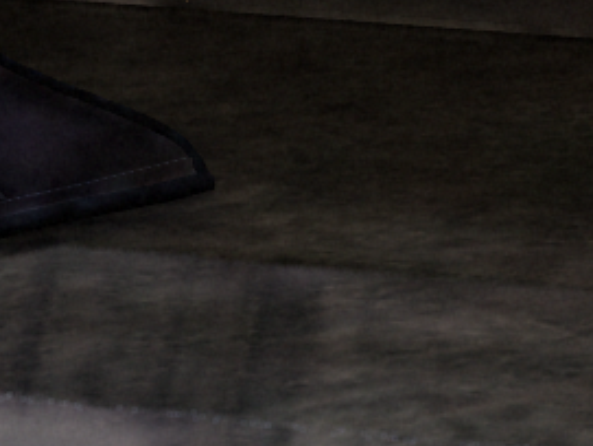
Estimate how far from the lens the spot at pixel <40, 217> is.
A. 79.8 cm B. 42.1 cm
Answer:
A. 79.8 cm
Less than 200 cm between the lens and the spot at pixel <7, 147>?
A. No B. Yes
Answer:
B. Yes
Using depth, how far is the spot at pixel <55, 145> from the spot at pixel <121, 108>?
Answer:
1.6 cm
